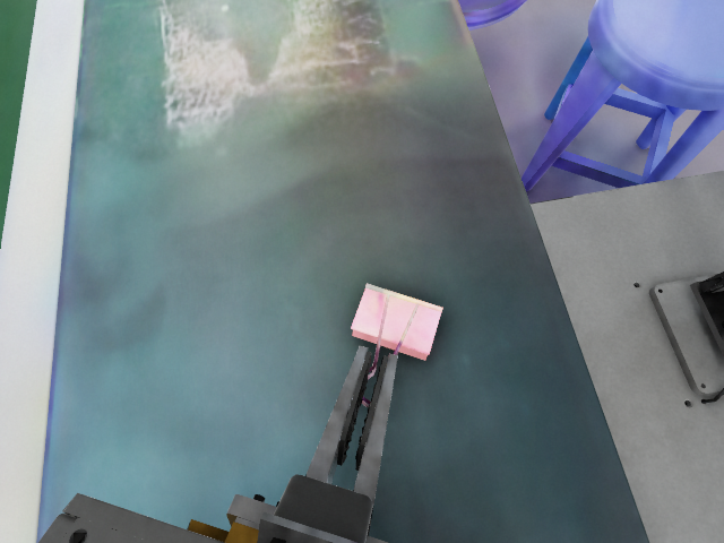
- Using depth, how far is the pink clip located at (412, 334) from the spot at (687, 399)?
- 63.1 centimetres
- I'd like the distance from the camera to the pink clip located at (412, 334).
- 21.9 centimetres
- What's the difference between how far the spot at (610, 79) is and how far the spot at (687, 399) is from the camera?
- 13.5 centimetres
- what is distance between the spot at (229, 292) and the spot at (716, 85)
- 84.0 centimetres
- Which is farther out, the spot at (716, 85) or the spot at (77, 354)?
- the spot at (716, 85)
